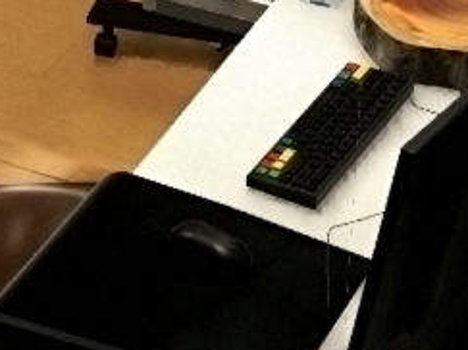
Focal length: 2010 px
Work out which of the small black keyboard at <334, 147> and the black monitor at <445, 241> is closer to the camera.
The black monitor.

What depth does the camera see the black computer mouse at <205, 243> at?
8.3 feet.

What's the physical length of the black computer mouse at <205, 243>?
0.4 feet.

